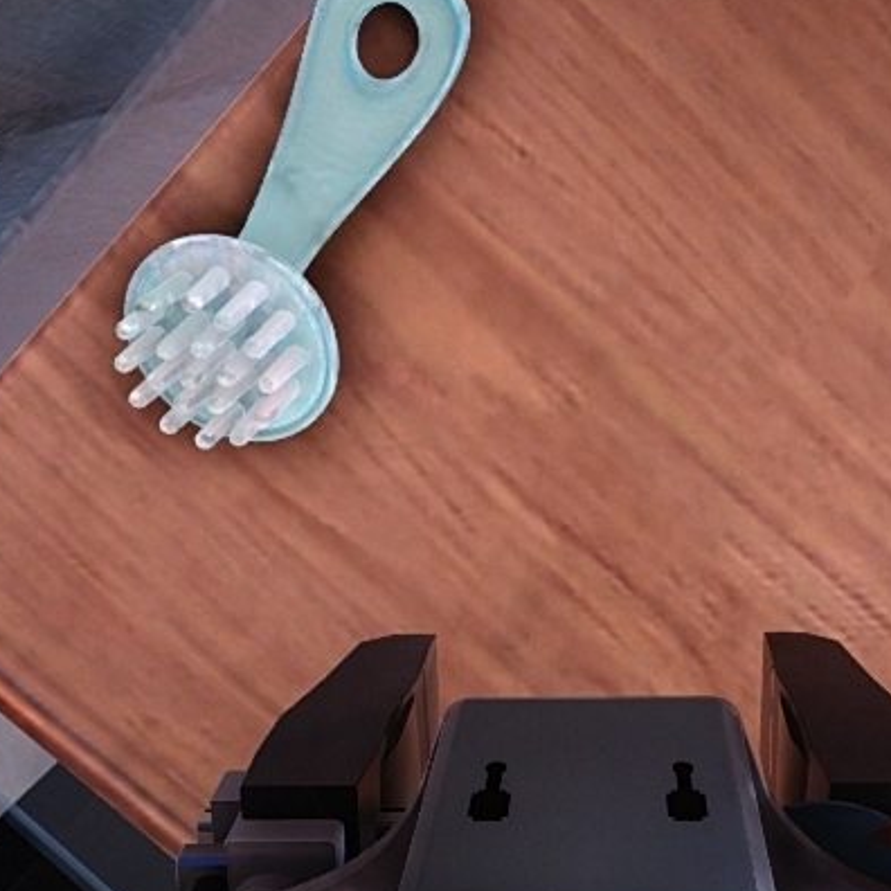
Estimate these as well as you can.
[request] Please give the horizontal and the vertical move that line up the jaws with the spot at pixel <289, 221>.
[reply] Left by 5.7cm; up by 6.6cm
[request] What move in the plane perpendicular to the gripper's axis makes the tool tip face the teal brush seen at <228, 376> head-on?
[reply] Left by 6.4cm; up by 4.2cm
[request] As the gripper's camera sees it, which way, up or down, to aim at the spot at pixel <577, 163>?
[reply] Up
[request] Give me the side offset to the spot at pixel <5, 428>, measured from the fingertips.
[reply] Left by 11.9cm
[request] What's the vertical misalignment between the gripper heading and the spot at pixel <5, 428>, seen in the wrist cam?
[reply] Up by 2.4cm
[request] What distance is the teal brush seen at <228, 376> from the camera at?
[reply] 20.0cm
